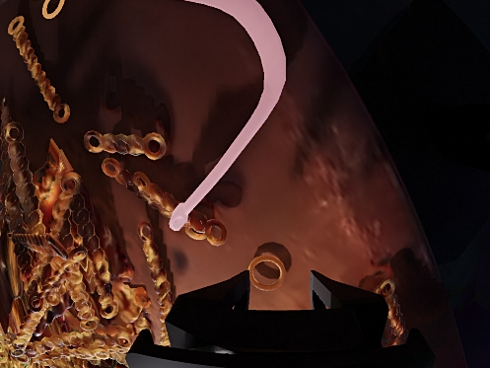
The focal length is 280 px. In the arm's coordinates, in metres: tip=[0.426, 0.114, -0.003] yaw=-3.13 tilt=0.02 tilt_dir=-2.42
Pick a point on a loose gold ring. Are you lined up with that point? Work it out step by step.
Loose gold ring: at (252, 263)
Where the gripper would land: (279, 261)
Offset right in the image ≈ -0.020 m
Offset up in the image ≈ -0.001 m
Image right, in the arm's axes = (cos(yaw), sin(yaw)) = (cos(-3.13), sin(-3.13)) = (-1.000, -0.012)
Image up, in the arm's axes = (-sin(yaw), cos(yaw)) = (0.012, -1.000)
Move = offset right * image right + offset up * image up = -0.020 * (-1.000, -0.012) + (-0.001) * (0.012, -1.000) = (0.020, 0.001) m
Goal = tip + move = (0.426, 0.114) + (0.020, 0.001) = (0.446, 0.115) m
Length of the move = sqrt(0.020^2 + 0.001^2) = 0.02002 m
Lined up (within 0.02 m)? 0.02002 >= 0.02, so no
